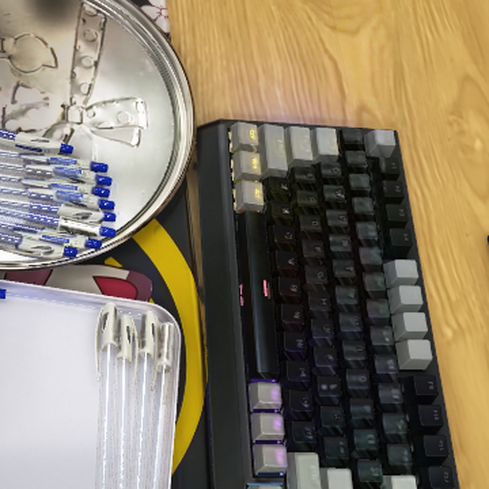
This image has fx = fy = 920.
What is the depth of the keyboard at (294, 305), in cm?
59.5
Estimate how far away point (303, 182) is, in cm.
61.9
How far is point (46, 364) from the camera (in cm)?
54.6
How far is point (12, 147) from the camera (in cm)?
60.4
